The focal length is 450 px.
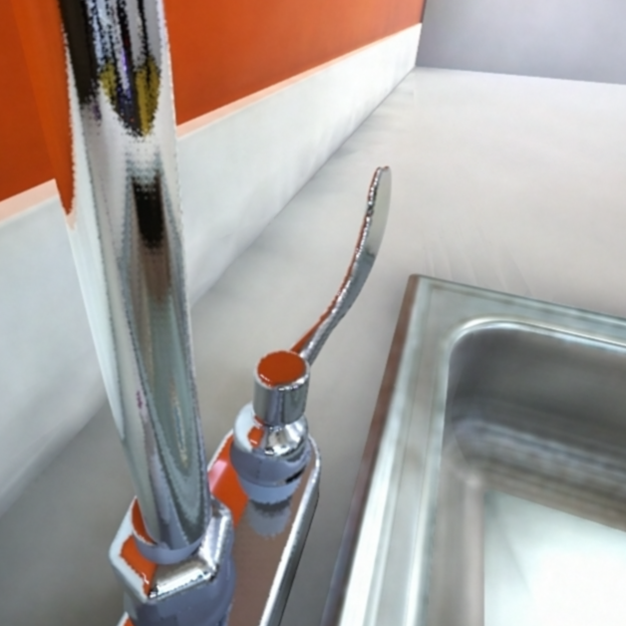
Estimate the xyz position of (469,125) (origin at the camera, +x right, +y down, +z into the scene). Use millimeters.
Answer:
(248, -299, 704)

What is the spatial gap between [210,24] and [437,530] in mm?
324

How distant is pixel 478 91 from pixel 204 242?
0.914 meters

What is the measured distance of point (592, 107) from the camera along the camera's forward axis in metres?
0.875

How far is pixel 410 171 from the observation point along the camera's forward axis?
20.00 inches

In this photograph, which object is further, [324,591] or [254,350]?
[254,350]

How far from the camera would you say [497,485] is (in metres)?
0.321

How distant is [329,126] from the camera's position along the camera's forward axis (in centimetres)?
49.5

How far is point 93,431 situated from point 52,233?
9.3cm

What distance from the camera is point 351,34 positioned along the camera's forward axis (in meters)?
0.537

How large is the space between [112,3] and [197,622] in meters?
0.141

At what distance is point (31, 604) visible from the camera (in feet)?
0.481

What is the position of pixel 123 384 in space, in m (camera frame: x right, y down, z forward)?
(-0.031, 0.012, 0.072)

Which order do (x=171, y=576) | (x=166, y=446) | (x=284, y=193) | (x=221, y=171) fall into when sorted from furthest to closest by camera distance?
(x=284, y=193), (x=221, y=171), (x=171, y=576), (x=166, y=446)

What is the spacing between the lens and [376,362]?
0.251m

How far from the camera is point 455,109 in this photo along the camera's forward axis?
0.794 meters

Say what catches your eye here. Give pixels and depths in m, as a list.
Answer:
- faucet handle [287,391]: 0.139 m
- faucet spout [105,114]: 0.047 m

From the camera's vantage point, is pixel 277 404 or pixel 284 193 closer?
pixel 277 404
